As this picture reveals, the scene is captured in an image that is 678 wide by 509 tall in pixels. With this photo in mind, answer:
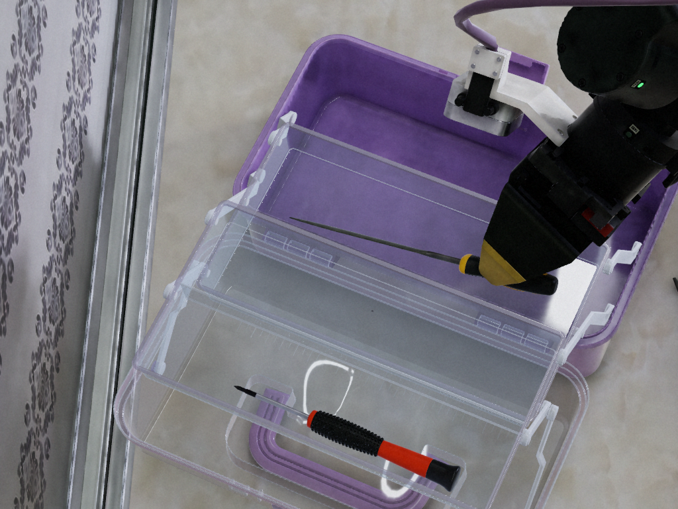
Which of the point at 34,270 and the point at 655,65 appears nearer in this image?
the point at 655,65

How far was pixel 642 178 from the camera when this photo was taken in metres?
1.10

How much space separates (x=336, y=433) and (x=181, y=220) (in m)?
0.27

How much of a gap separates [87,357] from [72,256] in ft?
0.25

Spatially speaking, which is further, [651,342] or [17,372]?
[651,342]

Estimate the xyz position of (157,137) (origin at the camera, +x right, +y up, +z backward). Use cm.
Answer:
(-13.1, 8.5, -135.8)

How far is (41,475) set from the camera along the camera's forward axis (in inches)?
46.29

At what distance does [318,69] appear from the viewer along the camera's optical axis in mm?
1304

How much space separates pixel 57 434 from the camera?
47.94 inches

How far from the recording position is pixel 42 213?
117.7 cm

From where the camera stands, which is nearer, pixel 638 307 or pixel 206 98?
pixel 638 307

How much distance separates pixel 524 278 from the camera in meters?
1.12

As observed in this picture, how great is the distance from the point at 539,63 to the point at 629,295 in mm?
181

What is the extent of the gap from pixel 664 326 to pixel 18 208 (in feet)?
1.44

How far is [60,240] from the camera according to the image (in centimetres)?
122.7

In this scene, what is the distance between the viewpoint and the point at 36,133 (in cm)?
116.2

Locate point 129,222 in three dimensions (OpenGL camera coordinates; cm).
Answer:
(-15.1, 2.3, -135.0)
